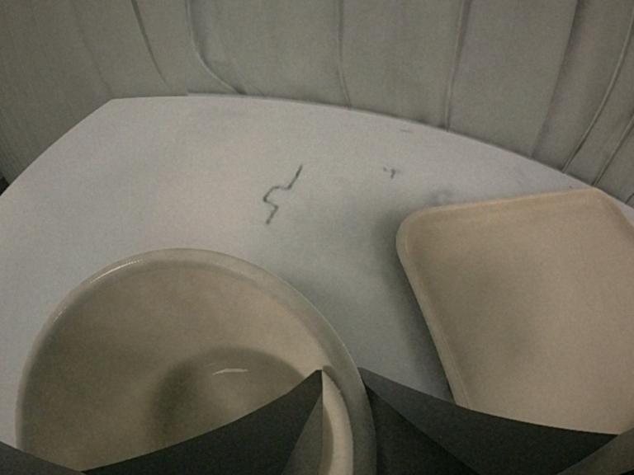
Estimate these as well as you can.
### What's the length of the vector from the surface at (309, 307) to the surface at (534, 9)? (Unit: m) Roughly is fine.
Approximately 0.31m.

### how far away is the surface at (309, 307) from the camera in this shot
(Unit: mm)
Approximately 61mm.

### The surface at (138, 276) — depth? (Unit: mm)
Approximately 71mm.

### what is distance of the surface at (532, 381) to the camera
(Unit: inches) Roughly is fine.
Approximately 5in.

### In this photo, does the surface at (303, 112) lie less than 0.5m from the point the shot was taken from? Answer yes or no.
Yes.

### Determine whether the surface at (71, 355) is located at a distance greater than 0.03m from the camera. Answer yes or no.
Yes.

